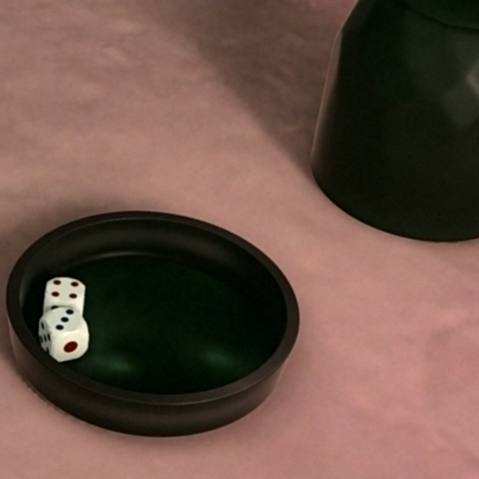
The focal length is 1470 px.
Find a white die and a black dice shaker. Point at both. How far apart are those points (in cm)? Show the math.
White die: at (69, 343), depth ≈ 40.8 cm
Black dice shaker: at (438, 92), depth ≈ 44.9 cm
Offset across the image ≈ 13.2 cm
Depth offset = 44.9 − 40.8 = 4.1 cm
Total distance = √(offset across the image² + depth offset²) = √(13.2² + 4.1²) = 13.8 cm
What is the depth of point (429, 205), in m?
0.473
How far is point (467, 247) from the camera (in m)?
0.483
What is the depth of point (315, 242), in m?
0.474
